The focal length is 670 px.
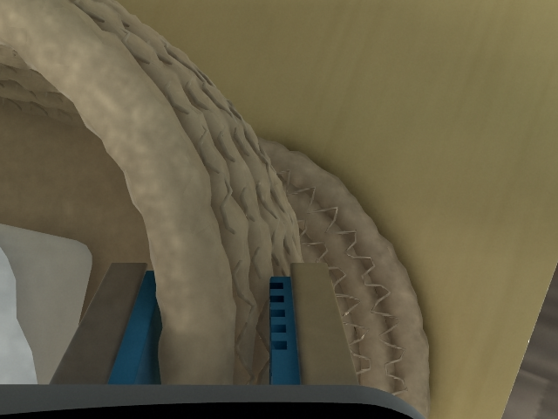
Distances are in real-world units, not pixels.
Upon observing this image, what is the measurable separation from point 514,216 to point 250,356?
11.2cm

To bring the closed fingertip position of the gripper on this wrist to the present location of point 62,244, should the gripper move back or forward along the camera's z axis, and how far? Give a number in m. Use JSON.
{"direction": "forward", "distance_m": 0.041}

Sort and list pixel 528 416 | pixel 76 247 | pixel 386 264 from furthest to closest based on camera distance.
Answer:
1. pixel 528 416
2. pixel 386 264
3. pixel 76 247

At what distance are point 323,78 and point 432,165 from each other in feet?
0.132

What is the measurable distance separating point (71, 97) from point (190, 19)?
123 millimetres

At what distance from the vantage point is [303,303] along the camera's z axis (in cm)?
9.4

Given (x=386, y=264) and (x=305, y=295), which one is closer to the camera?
(x=305, y=295)

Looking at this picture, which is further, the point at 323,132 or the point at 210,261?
the point at 323,132

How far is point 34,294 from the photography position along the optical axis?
138 millimetres

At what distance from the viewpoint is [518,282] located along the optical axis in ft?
0.603

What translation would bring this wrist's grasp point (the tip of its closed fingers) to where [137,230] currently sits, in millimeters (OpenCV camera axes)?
(-25, -14, 56)

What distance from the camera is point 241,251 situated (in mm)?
97

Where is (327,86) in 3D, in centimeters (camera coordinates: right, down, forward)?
(1.4, -3.6, 19.7)

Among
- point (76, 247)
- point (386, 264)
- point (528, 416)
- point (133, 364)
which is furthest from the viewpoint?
point (528, 416)

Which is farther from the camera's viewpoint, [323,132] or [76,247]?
[323,132]

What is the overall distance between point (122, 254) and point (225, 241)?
3.01 inches

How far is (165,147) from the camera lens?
8.9 centimetres

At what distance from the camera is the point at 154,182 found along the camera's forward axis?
0.088 metres

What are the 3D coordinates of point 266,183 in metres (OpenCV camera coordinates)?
(-0.002, -0.004, 0.112)

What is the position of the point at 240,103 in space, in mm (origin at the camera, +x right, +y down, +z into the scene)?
(-12, -32, 200)

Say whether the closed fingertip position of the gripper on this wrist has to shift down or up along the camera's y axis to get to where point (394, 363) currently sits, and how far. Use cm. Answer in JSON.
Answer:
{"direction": "down", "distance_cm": 2.2}

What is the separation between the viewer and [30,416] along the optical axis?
20 millimetres

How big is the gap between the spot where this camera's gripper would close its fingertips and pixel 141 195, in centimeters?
3.0

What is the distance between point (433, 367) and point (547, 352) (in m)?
0.779

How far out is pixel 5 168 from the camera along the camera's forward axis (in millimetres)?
173

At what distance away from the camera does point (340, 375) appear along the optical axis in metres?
0.079
